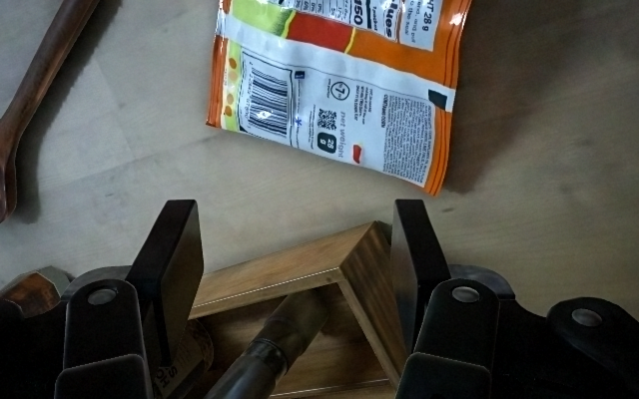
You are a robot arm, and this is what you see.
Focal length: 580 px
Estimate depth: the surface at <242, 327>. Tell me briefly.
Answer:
379 mm, roughly.
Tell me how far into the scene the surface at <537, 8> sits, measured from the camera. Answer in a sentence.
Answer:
I'd say 243 mm.
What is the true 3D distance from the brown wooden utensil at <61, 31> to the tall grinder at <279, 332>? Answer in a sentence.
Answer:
My estimate is 215 mm.
